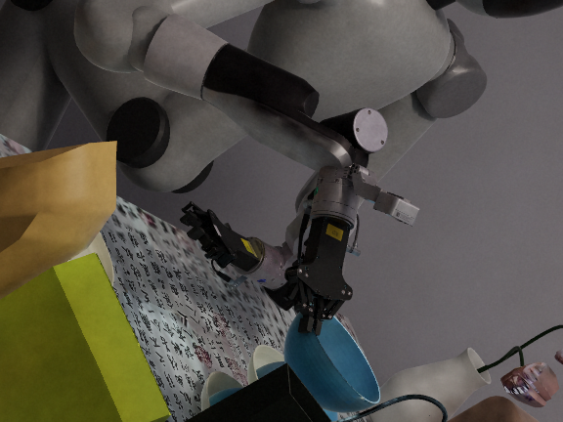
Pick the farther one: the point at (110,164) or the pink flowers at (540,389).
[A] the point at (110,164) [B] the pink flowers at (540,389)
[B]
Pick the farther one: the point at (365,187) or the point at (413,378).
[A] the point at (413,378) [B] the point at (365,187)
[A]
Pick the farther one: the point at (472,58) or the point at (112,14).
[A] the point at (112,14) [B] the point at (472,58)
[B]
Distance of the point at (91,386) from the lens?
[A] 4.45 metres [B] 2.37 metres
[B]
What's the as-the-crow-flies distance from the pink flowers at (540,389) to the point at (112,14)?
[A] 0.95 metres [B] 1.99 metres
[A]
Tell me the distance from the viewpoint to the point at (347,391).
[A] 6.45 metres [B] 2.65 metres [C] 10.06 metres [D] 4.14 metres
[B]
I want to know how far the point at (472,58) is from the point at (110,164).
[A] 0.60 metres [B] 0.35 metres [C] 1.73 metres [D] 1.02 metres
[D]
